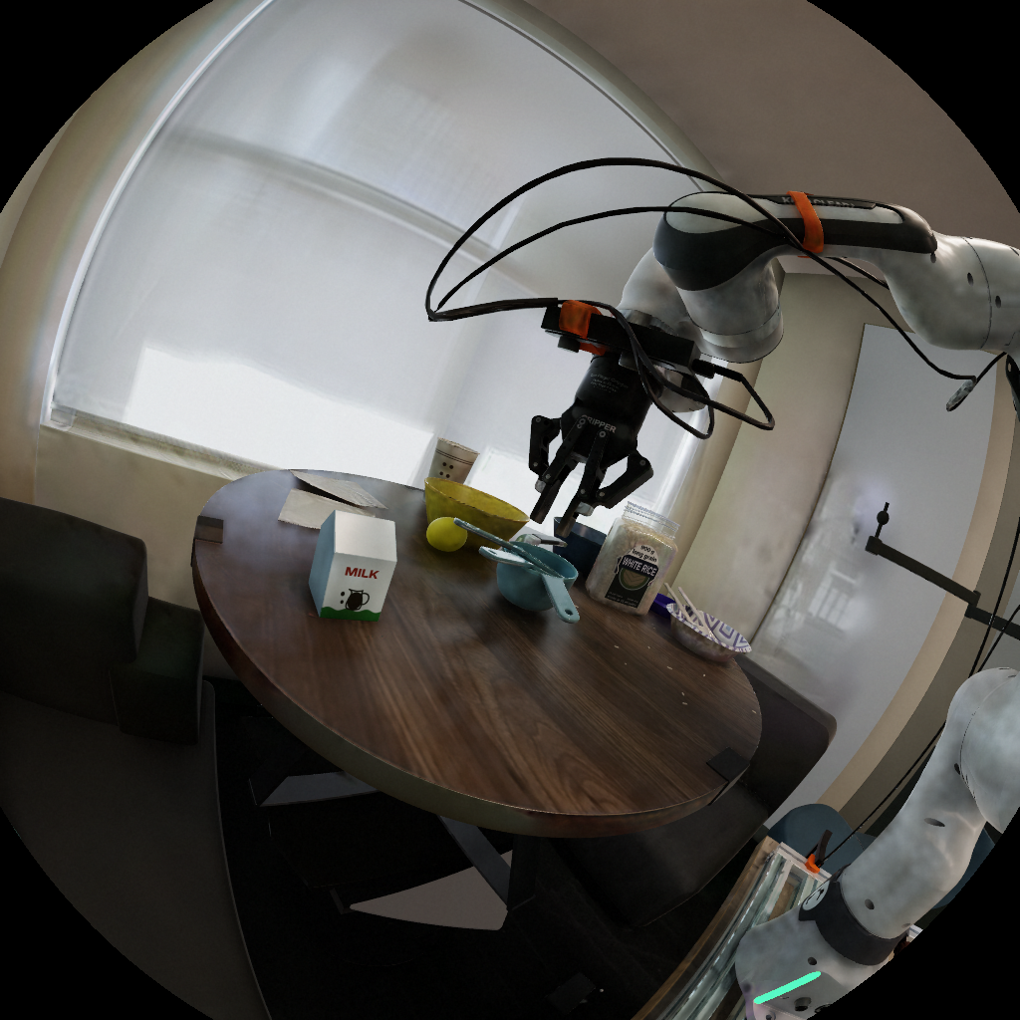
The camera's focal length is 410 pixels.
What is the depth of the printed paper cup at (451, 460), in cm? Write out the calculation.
Physical size ≈ 7.5 cm
Edges: (433, 456), (471, 466)
Size in the image = √((471 - 433)² + (466 - 456)²) = 39 px
Depth = focal length · physical size / size in the image = 410 · 7.5 / 39 = 78.8 cm
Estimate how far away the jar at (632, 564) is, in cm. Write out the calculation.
Physical size ≈ 15.1 cm
Edges: (613, 607), (656, 513)
Size in the image = √((656 - 613)² + (607 - 513)²) = 103 px
Depth = focal length · physical size / size in the image = 410 · 15.1 / 103 = 60.1 cm
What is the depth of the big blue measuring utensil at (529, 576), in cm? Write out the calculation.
Physical size ≈ 8.4 cm
Edges: (497, 566), (569, 589)
Size in the image = √((569 - 497)² + (589 - 566)²) = 76 px
Depth = focal length · physical size / size in the image = 410 · 8.4 / 76 = 45.3 cm
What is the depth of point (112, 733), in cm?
50.1
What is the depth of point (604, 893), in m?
0.937
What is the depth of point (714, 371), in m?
0.267
